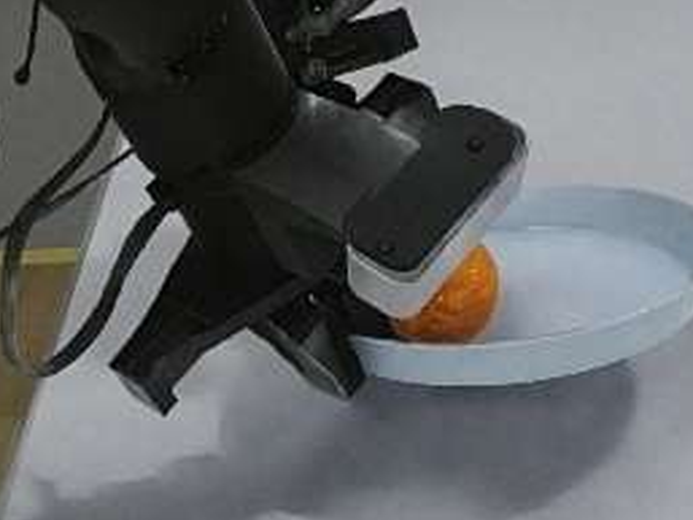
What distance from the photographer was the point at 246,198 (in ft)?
1.391

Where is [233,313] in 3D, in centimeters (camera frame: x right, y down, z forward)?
(-3.8, 1.8, 44.7)

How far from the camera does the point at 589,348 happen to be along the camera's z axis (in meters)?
0.495

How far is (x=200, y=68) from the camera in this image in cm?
38.9

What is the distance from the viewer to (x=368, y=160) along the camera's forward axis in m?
0.410

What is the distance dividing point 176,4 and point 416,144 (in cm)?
8.7

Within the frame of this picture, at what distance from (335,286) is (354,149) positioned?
0.333 ft

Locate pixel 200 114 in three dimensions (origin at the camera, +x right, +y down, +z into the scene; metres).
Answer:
(-0.044, -0.045, 0.403)

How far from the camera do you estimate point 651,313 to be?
0.499 meters

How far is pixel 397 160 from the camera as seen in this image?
0.410 meters

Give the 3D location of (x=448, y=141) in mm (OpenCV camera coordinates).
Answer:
(31, -36, 412)

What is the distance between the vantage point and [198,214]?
1.431 feet

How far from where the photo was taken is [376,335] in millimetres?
520

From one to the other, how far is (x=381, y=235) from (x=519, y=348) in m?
0.112

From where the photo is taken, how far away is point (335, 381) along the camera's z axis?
1.659ft
